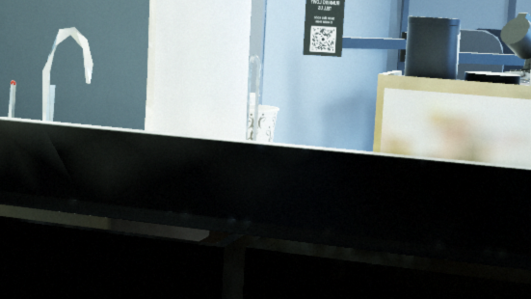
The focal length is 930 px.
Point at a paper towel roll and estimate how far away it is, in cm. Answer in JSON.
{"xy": [183, 82], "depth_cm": 128.4}
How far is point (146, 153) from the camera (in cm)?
125.5
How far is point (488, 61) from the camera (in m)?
2.434
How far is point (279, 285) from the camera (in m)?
1.295
